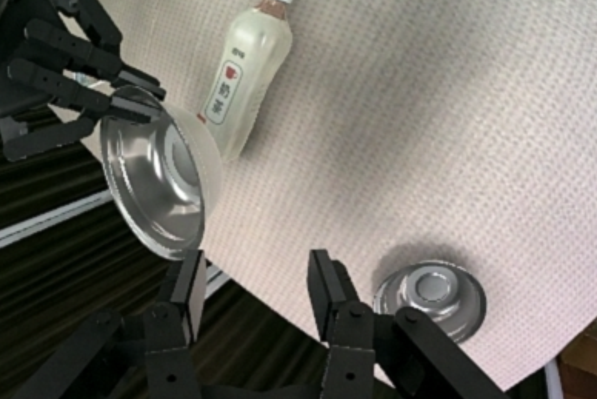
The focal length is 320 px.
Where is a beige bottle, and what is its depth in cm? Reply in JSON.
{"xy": [240, 94], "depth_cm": 33.6}
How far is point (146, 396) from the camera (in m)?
0.44
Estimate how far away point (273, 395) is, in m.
0.07
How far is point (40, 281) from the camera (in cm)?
66.0
